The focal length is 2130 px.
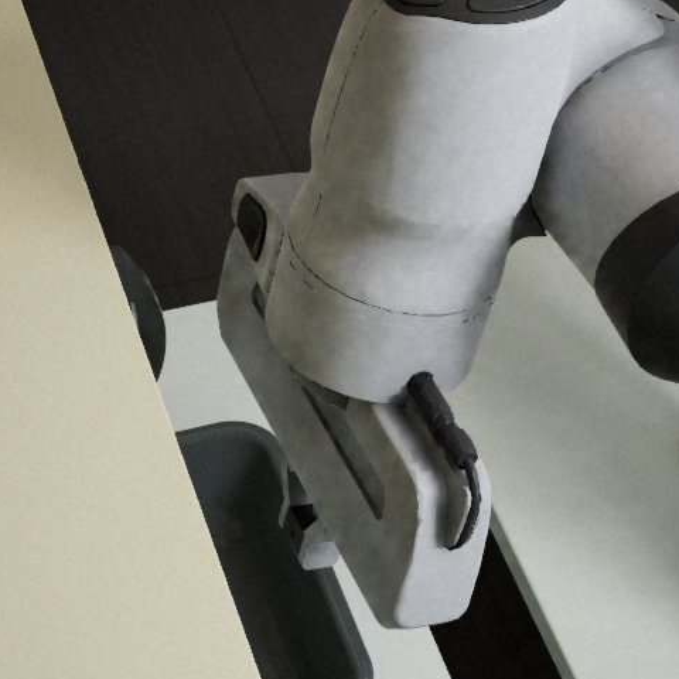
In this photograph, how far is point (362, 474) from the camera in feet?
2.801

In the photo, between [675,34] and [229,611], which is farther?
[675,34]

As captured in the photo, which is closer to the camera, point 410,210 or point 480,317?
point 410,210

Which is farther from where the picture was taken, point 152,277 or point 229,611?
point 152,277

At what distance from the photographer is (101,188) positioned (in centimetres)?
236.3

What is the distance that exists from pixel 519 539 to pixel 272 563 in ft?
0.649

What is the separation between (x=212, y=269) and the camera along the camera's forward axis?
226.7cm

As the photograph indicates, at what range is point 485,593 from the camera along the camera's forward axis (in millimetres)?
1947

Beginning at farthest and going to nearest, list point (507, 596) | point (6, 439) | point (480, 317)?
1. point (507, 596)
2. point (480, 317)
3. point (6, 439)

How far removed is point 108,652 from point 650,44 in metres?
0.310

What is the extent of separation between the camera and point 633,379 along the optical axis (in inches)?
60.24

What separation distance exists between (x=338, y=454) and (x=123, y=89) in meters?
1.678

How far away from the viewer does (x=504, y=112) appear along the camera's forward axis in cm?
76.2

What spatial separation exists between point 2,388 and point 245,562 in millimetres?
549

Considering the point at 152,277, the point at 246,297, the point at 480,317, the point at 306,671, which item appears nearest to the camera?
the point at 480,317

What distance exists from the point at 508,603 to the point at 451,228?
46.83 inches

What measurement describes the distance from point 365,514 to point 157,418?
0.107 meters

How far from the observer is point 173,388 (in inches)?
53.52

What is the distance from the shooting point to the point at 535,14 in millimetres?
750

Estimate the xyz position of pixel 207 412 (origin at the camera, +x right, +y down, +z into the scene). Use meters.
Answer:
(-0.083, 0.046, 1.344)

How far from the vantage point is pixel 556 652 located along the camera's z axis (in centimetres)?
136.6

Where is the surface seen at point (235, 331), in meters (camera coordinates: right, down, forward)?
(-0.046, -0.003, 0.950)

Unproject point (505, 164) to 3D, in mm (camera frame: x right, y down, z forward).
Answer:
(61, -64, 778)
